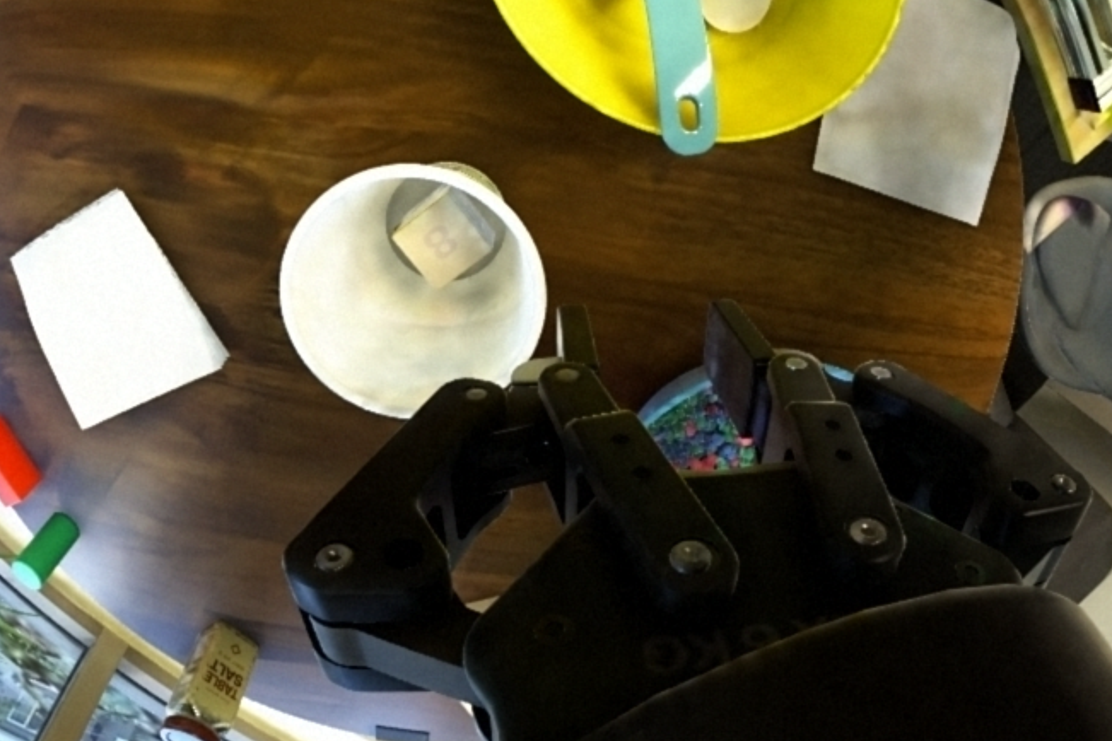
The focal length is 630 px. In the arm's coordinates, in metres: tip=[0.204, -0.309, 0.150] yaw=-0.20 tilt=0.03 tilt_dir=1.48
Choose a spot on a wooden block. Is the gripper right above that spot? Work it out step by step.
Wooden block: at (436, 226)
Where the gripper would land: (591, 214)
Gap right in the image ≈ -0.067 m
Gap up in the image ≈ 0.012 m
Image right, in the arm's axes = (cos(yaw), sin(yaw)) = (cos(-0.20), sin(-0.20)) = (0.980, -0.199)
Image up, in the arm's axes = (-sin(yaw), cos(yaw)) = (0.199, 0.980)
Move = gap right × image right + gap up × image up = -0.067 × (0.980, -0.199) + 0.012 × (0.199, 0.980) = (-0.063, 0.025) m
Target = tip + move = (0.204, -0.309) + (-0.063, 0.025) = (0.141, -0.284) m
Distance to move = √((-0.063)² + 0.025²) = 0.068 m
Lined up (within 0.02 m)? 0.068 ≥ 0.02, so no
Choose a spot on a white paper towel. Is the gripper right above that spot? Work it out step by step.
White paper towel: at (134, 347)
Where the gripper would land: (591, 214)
Gap right in the image ≈ -0.264 m
Gap up in the image ≈ -0.060 m
Image right, in the arm's axes = (cos(yaw), sin(yaw)) = (cos(-0.20), sin(-0.20)) = (0.980, -0.199)
Image up, in the arm's axes = (-sin(yaw), cos(yaw)) = (0.199, 0.980)
Move = gap right × image right + gap up × image up = -0.264 × (0.980, -0.199) + (-0.060) × (0.199, 0.980) = (-0.271, -0.006) m
Target = tip + move = (0.204, -0.309) + (-0.271, -0.006) = (-0.067, -0.315) m
Distance to move = √((-0.271)² + (-0.006)²) = 0.271 m
Lined up (within 0.02 m)? 0.271 ≥ 0.02, so no
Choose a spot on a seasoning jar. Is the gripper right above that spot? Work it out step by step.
Seasoning jar: at (228, 654)
Where the gripper would land: (591, 214)
Gap right in the image ≈ -0.269 m
Gap up in the image ≈ -0.308 m
Image right, in the arm's axes = (cos(yaw), sin(yaw)) = (cos(-0.20), sin(-0.20)) = (0.980, -0.199)
Image up, in the arm's axes = (-sin(yaw), cos(yaw)) = (0.199, 0.980)
Move = gap right × image right + gap up × image up = -0.269 × (0.980, -0.199) + (-0.308) × (0.199, 0.980) = (-0.325, -0.248) m
Target = tip + move = (0.204, -0.309) + (-0.325, -0.248) = (-0.121, -0.557) m
Distance to move = √((-0.325)² + (-0.248)²) = 0.409 m
Lined up (within 0.02 m)? 0.409 ≥ 0.02, so no
